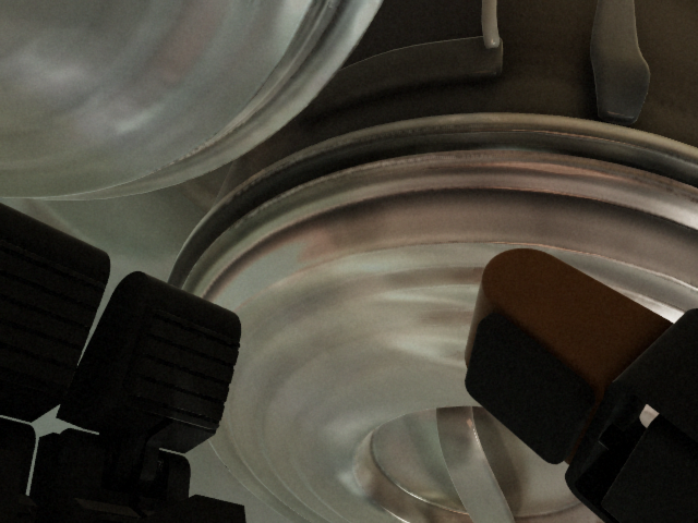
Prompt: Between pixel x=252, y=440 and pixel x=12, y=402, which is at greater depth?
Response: Pixel x=252, y=440

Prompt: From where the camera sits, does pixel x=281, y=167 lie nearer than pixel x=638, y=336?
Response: No

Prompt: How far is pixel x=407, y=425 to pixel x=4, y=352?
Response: 319 mm

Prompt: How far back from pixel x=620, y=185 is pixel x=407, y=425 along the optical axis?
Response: 111 mm

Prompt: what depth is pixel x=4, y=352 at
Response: 118 mm

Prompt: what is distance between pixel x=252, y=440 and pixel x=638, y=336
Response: 355 mm

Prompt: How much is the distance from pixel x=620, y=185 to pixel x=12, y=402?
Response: 249 mm

